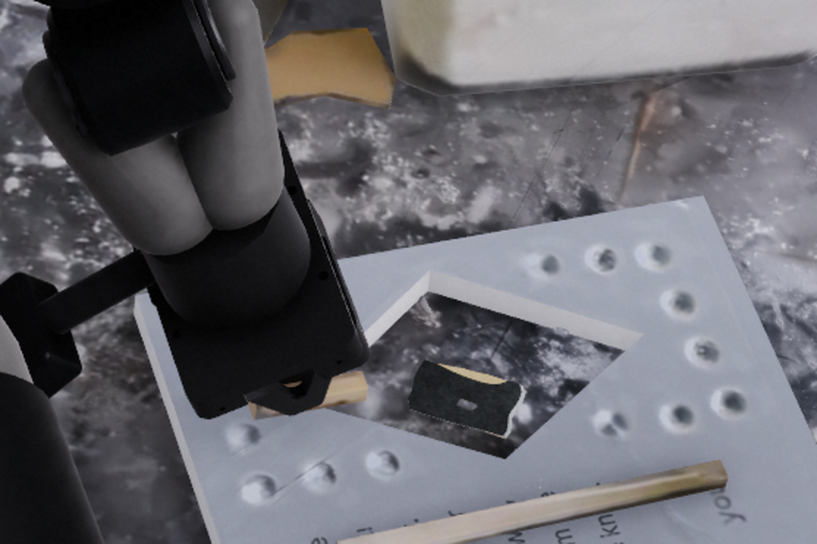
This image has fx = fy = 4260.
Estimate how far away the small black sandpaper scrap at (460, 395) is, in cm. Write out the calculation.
Real span: about 4.2 cm
Edge pixels: (413, 381), (515, 411)
Apparent span = sqrt((515 - 413)^2 + (411 - 381)^2) = 106 px
Distance from the camera = focal length * real span / apparent span = 4260 * 4.2 / 106 = 168.8 cm
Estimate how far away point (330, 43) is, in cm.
179.0
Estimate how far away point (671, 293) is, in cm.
171.0
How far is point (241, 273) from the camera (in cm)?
150.4
